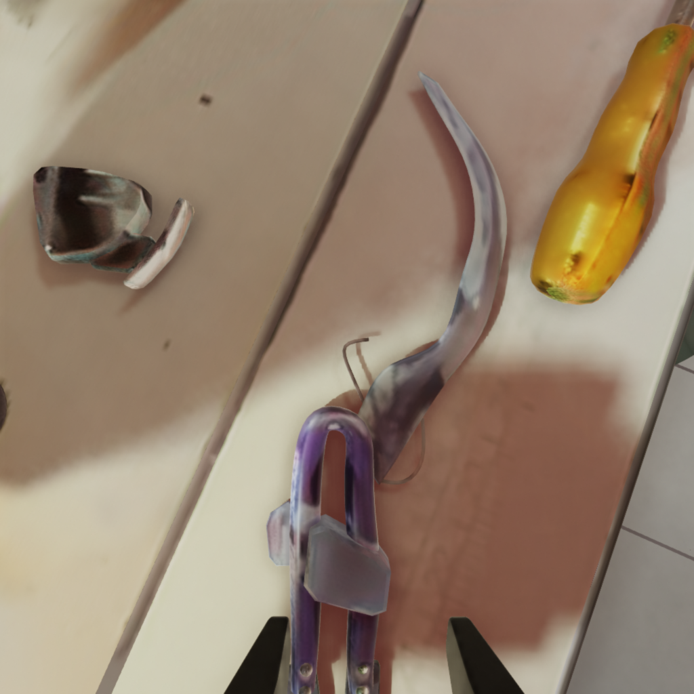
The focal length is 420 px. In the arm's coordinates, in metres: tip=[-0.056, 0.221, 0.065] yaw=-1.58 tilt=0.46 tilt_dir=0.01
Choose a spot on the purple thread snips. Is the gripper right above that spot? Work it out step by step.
Purple thread snips: pixel (355, 578)
Spot straight below the gripper: (366, 603)
Gap right in the image ≈ -0.003 m
Gap up in the image ≈ 0.006 m
Image right, in the arm's axes = (cos(yaw), sin(yaw)) = (cos(-1.58), sin(-1.58)) = (-0.009, -1.000)
Image up, in the arm's axes = (-sin(yaw), cos(yaw)) = (1.000, -0.009)
Move = gap right × image right + gap up × image up = -0.003 × (-0.009, -1.000) + 0.006 × (1.000, -0.009) = (0.006, 0.003) m
Goal = tip + move = (-0.056, 0.221) + (0.006, 0.003) = (-0.050, 0.224) m
Distance to move = √(0.006² + 0.003²) = 0.007 m
Lined up (within 0.02 m)? 0.007 < 0.02, so yes
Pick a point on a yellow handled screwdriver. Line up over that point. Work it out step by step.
Yellow handled screwdriver: pixel (600, 186)
Spot straight below the gripper: (366, 603)
Gap right in the image ≈ 0.062 m
Gap up in the image ≈ 0.106 m
Image right, in the arm's axes = (cos(yaw), sin(yaw)) = (cos(-1.58), sin(-1.58)) = (-0.009, -1.000)
Image up, in the arm's axes = (-sin(yaw), cos(yaw)) = (1.000, -0.009)
Move = gap right × image right + gap up × image up = 0.062 × (-0.009, -1.000) + 0.106 × (1.000, -0.009) = (0.105, -0.063) m
Goal = tip + move = (-0.056, 0.221) + (0.105, -0.063) = (0.049, 0.158) m
Distance to move = √(0.105² + (-0.063)²) = 0.122 m
Lined up already (within 0.02 m)? 0.122 ≥ 0.02, so no
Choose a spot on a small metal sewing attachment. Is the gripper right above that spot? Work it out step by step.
Small metal sewing attachment: pixel (94, 216)
Spot straight below the gripper: (366, 603)
Gap right in the image ≈ -0.079 m
Gap up in the image ≈ 0.104 m
Image right, in the arm's axes = (cos(yaw), sin(yaw)) = (cos(-1.58), sin(-1.58)) = (-0.009, -1.000)
Image up, in the arm's axes = (-sin(yaw), cos(yaw)) = (1.000, -0.009)
Move = gap right × image right + gap up × image up = -0.079 × (-0.009, -1.000) + 0.104 × (1.000, -0.009) = (0.105, 0.078) m
Goal = tip + move = (-0.056, 0.221) + (0.105, 0.078) = (0.049, 0.299) m
Distance to move = √(0.105² + 0.078²) = 0.131 m
Lined up (within 0.02 m)? 0.131 ≥ 0.02, so no
